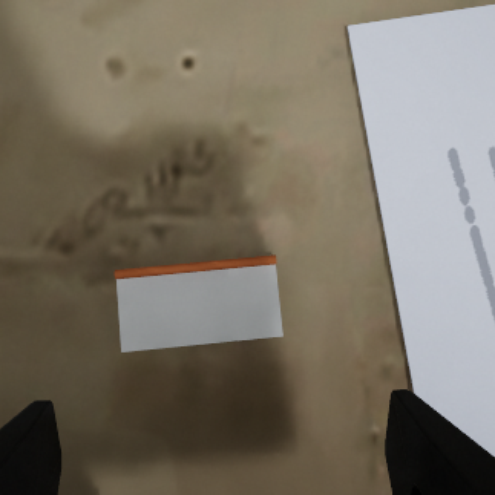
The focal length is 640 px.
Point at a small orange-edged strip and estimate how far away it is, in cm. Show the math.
Pixel: (160, 322)
Edges: (118, 311), (278, 296)
Apparent size = √((278 − 118)² + (311 − 296)²) = 161 px
Real size ≈ 4.0 cm
Depth = focal length × real size / apparent size = 640 × 4.0 / 161 = 15.9 cm
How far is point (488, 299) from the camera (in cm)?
16.0
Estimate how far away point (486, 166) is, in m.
0.165
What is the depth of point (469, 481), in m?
0.074
